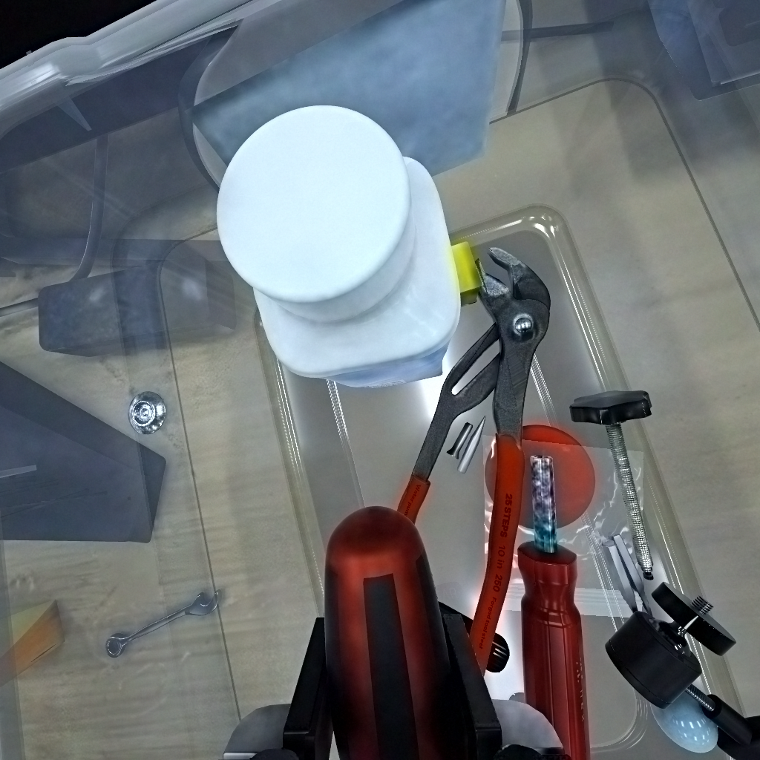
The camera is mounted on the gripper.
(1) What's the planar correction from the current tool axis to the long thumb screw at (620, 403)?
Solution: To line the gripper up with the long thumb screw at (620, 403) in its own frame, it should move 4.5 inches right and 3.0 inches up.
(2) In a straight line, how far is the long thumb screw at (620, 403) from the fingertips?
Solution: The fingertips are 5.7 inches from the long thumb screw at (620, 403).
